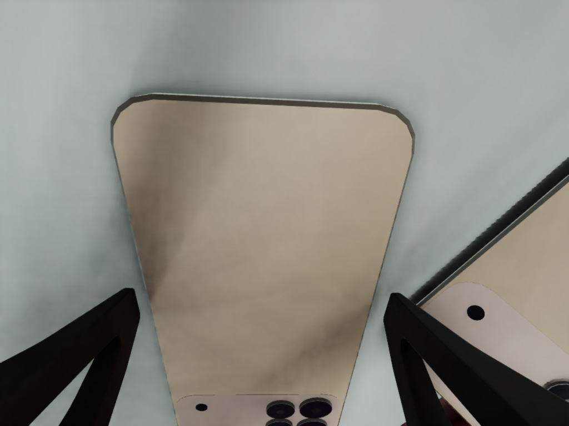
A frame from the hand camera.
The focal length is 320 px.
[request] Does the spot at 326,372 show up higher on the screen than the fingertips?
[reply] No
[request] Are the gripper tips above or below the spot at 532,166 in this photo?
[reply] Below
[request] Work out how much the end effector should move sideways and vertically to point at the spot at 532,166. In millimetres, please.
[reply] Right: 82 millimeters, up: 47 millimeters
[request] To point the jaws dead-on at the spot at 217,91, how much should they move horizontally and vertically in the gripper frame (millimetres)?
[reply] Left: 10 millimeters, up: 69 millimeters
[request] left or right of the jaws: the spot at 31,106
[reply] Left
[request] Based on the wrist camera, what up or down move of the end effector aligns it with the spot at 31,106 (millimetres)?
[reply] Up: 66 millimeters
